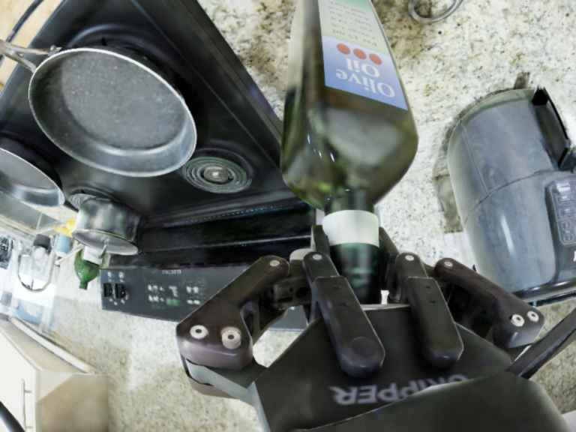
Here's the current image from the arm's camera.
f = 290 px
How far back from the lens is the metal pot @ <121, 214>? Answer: 26.0 inches
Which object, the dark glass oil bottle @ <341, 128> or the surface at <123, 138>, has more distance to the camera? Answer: The surface at <123, 138>
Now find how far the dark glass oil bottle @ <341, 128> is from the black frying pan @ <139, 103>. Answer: 13.5 inches
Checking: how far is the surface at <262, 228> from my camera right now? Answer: 25.9 inches
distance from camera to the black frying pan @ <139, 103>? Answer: 13.9 inches
